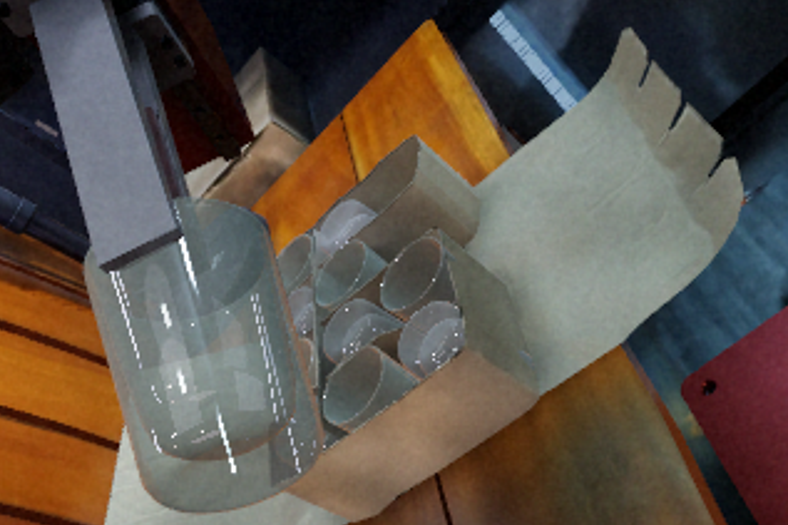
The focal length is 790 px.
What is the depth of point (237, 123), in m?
0.30
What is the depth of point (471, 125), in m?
0.62
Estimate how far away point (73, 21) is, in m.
0.22
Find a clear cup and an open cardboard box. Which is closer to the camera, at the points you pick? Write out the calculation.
Clear cup: pixel (222, 347), depth ~ 17.5 cm
Open cardboard box: pixel (572, 277), depth ~ 45.9 cm
Compare the depths: 17.5 < 45.9
Closer: clear cup
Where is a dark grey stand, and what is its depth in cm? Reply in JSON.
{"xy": [13, 220], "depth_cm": 72.0}
